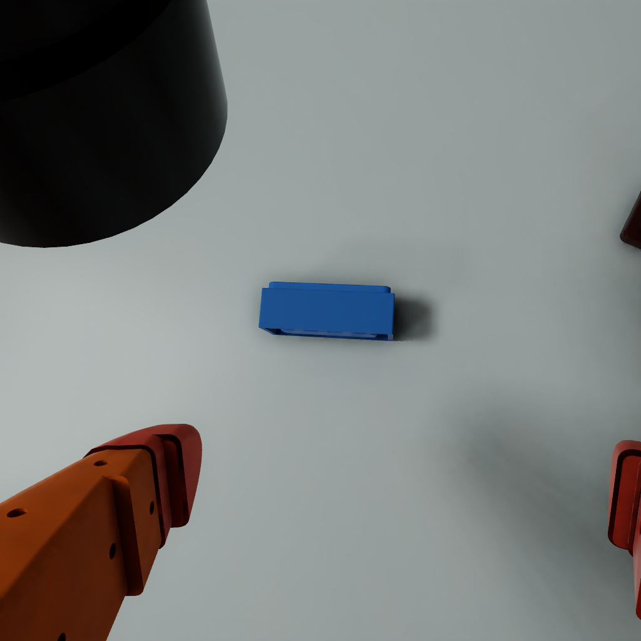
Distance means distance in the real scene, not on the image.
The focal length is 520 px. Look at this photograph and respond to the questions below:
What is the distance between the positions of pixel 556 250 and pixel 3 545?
0.130 m

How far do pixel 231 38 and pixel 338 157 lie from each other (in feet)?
0.165

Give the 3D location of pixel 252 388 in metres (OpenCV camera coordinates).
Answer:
(-0.018, 0.018, 0.138)

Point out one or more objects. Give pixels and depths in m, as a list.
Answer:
- blue rectangular block (288,315): 0.123 m

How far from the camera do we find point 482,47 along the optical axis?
143mm

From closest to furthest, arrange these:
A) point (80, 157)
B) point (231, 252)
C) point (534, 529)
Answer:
point (80, 157), point (534, 529), point (231, 252)

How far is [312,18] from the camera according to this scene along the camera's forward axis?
0.151 m

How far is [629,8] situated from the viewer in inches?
5.48

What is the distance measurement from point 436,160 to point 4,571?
13.1 cm

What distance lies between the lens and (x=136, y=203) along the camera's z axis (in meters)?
0.023

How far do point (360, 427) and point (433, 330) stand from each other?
0.031 meters

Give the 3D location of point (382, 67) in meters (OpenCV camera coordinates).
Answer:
(0.017, -0.071, 0.146)

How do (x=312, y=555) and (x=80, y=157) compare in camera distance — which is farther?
(x=312, y=555)

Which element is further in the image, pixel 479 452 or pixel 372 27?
pixel 372 27

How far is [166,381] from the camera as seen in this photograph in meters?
0.141

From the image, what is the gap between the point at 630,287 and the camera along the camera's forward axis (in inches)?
5.08

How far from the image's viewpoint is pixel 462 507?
0.127 meters

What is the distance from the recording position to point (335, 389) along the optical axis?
135 mm
